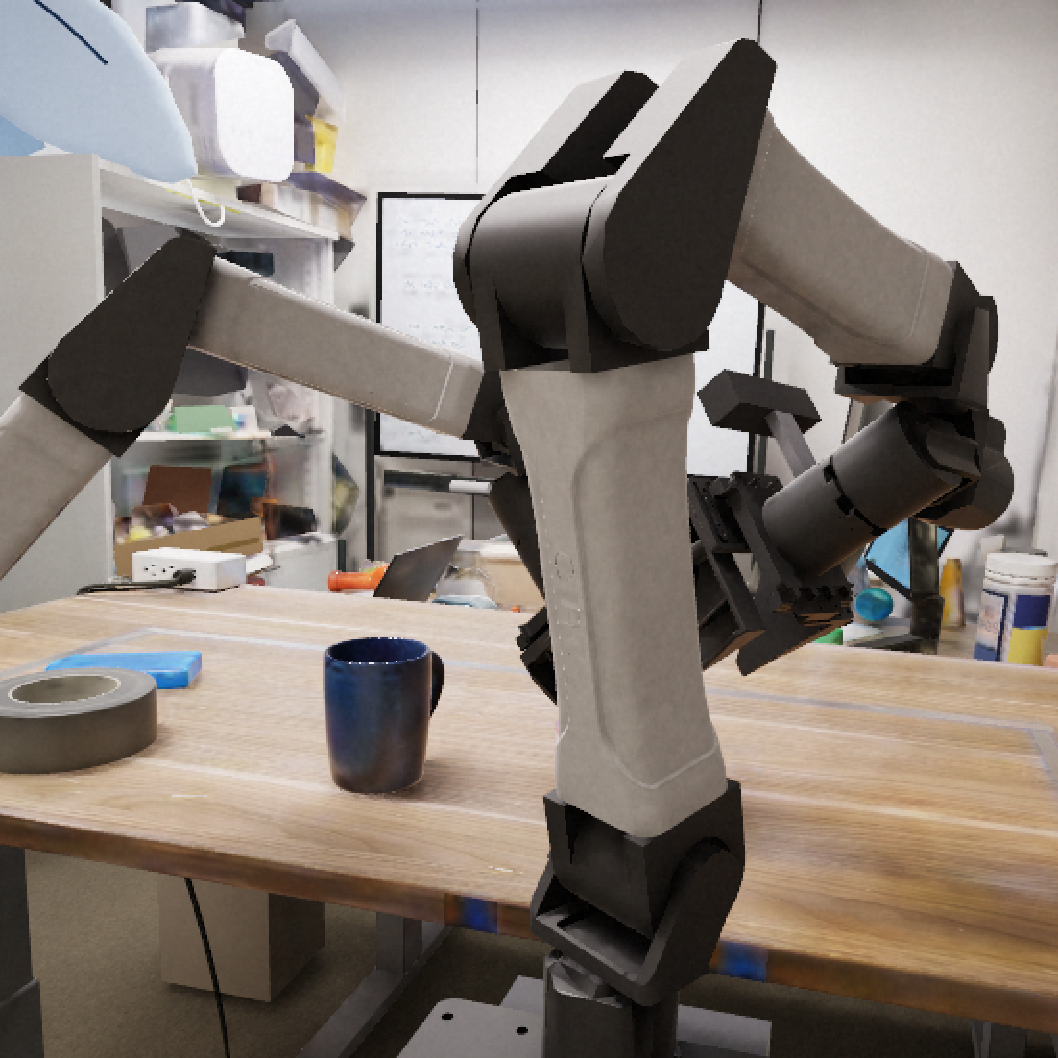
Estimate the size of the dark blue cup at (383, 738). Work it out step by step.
True size ≈ 12.9 cm
Endpoints: (383, 637), (383, 794)
Size in the image = 794 - 637 = 157 px
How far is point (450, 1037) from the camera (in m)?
0.479
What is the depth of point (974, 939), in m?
0.594
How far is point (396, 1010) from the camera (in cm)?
189.5
